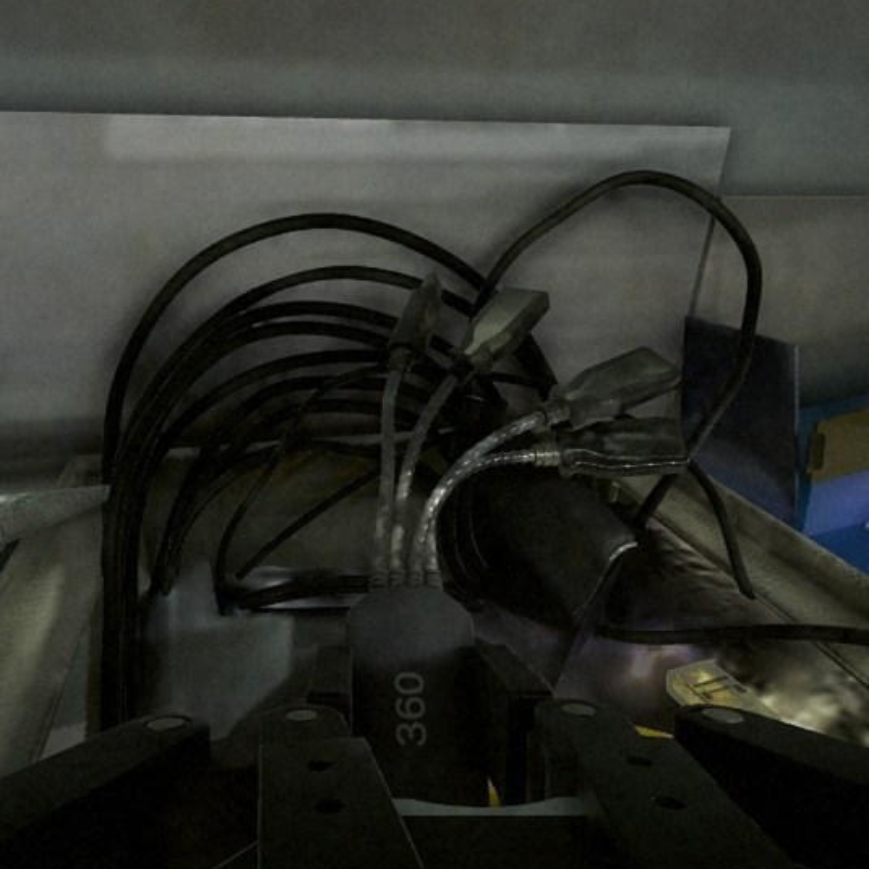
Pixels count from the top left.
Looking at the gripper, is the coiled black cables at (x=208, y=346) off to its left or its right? Left, judging by the image.
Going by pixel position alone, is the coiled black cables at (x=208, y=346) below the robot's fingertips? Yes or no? No.
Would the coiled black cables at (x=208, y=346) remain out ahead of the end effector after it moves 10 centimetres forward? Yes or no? no
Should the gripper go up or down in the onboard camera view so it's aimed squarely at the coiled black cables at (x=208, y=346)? Up, in its own frame.
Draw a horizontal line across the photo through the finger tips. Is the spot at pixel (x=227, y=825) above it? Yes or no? No.
